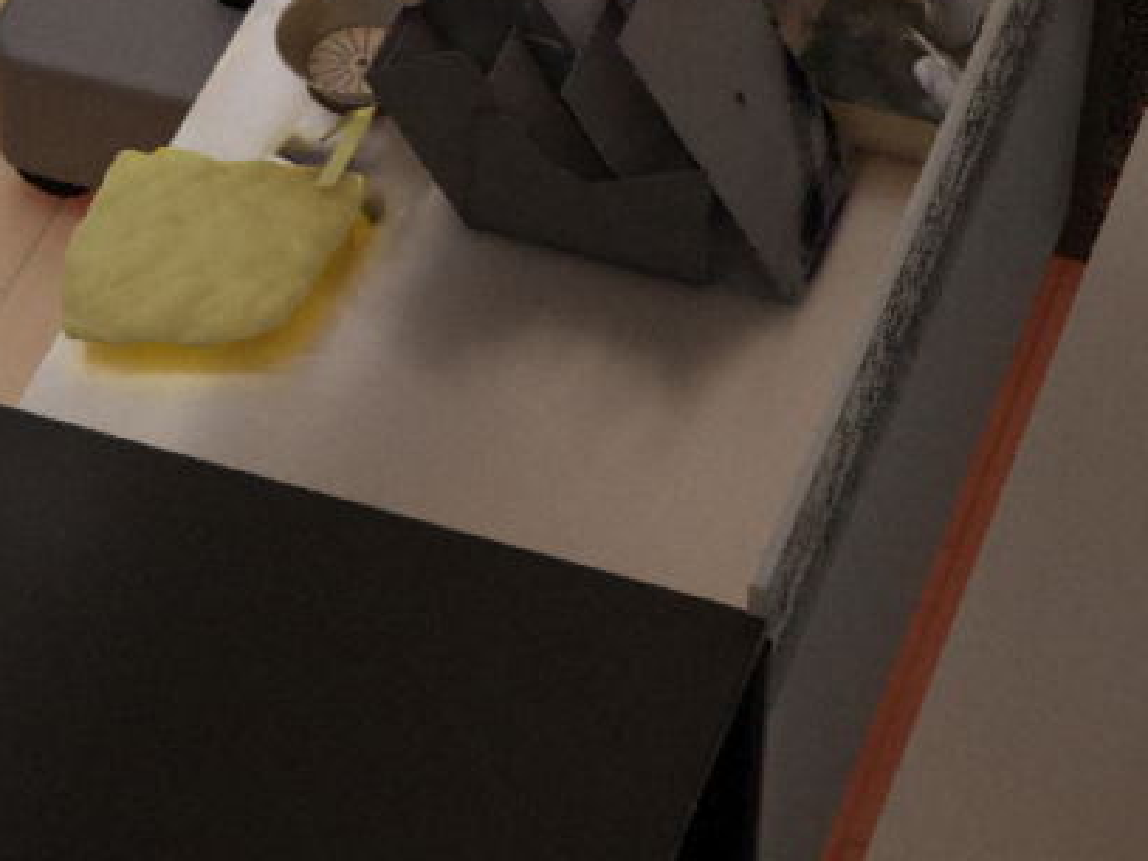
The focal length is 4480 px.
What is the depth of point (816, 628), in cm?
442.7
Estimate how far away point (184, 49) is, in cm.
553.9
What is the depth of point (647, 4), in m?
4.30
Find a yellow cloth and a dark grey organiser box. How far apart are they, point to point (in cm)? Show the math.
Yellow cloth: at (246, 241), depth ≈ 440.1 cm
Dark grey organiser box: at (661, 103), depth ≈ 428.6 cm
Gap across the image ≈ 41.8 cm
Depth gap = 440.1 - 428.6 = 11.5 cm
Straight-line distance = √(gap across the image² + depth gap²) = √(41.8² + 11.5²) = 43.4 cm
